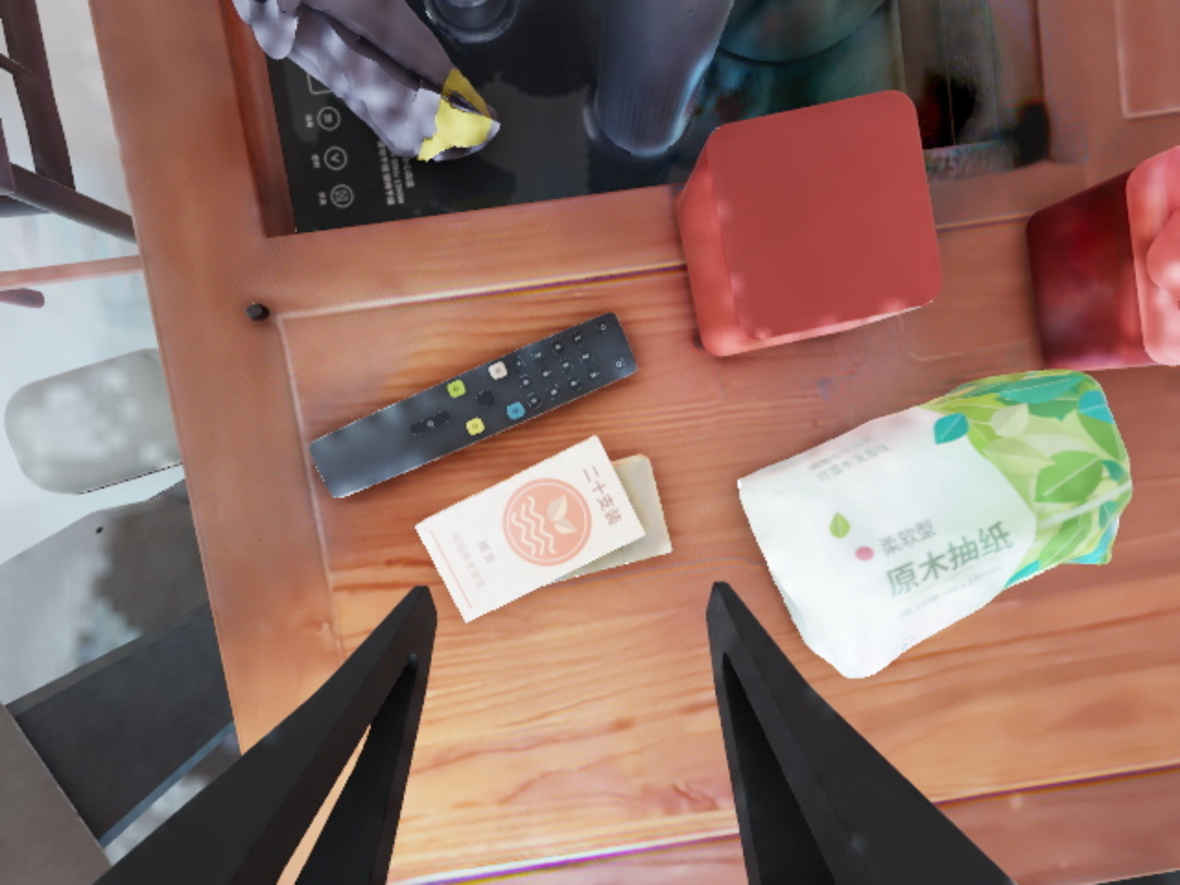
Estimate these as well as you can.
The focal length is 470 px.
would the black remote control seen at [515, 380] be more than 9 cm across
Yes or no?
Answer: no
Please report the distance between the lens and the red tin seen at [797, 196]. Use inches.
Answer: 8.0
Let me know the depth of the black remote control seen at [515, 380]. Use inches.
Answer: 9.9
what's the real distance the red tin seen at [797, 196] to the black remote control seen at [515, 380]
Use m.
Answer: 0.155
